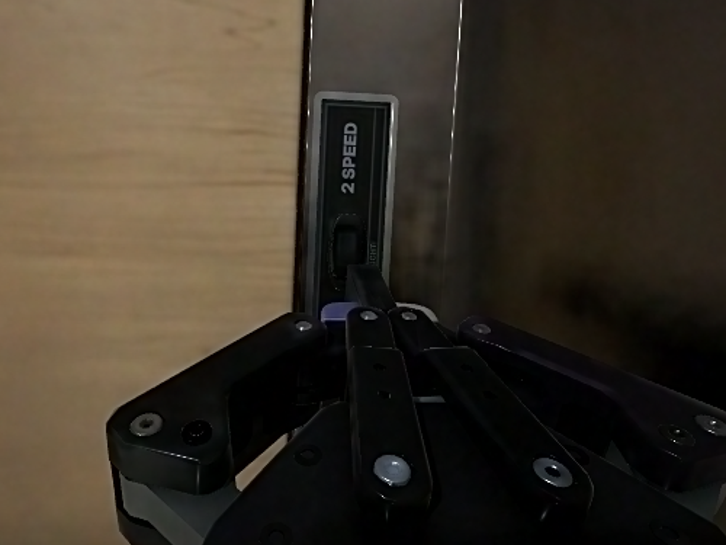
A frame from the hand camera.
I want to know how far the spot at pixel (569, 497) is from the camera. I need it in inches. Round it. 3 inches
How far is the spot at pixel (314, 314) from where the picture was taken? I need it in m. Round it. 0.20 meters
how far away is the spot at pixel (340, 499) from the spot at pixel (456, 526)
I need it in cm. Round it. 2 centimeters
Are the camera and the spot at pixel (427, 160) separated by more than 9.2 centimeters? yes
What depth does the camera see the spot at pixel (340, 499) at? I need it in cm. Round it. 8 centimeters
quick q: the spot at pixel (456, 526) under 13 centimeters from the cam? yes
